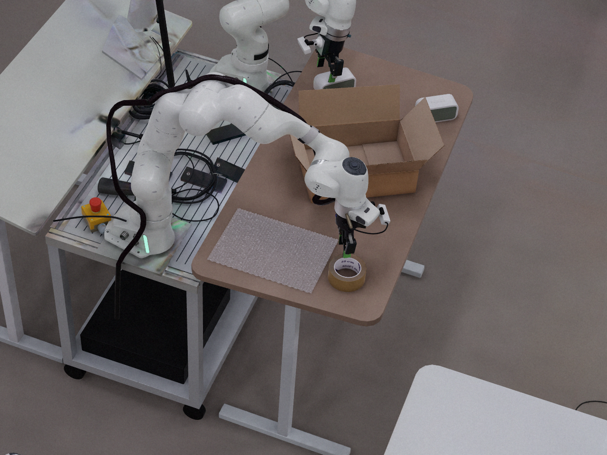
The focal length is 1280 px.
Prompt: What is the true length of the bubble wrap seen at (246, 240), not its size in pixels? (in feet)
Response: 1.1 ft

Prompt: Tell me the distance from the camera to the bubble wrap seen at (246, 240). (in feet)
Response: 13.0 ft

